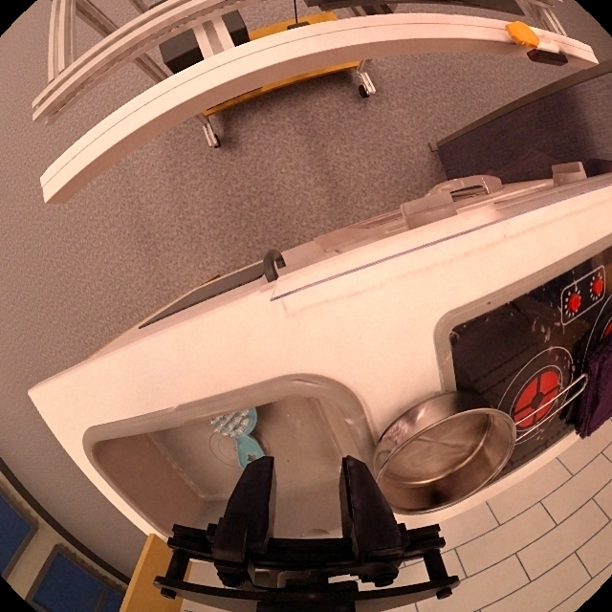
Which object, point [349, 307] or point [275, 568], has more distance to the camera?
Point [349, 307].

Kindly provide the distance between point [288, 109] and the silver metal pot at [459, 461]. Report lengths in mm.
Around 840mm.

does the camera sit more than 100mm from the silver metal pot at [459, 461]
Yep.

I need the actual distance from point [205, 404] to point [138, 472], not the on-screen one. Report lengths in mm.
Around 163mm.

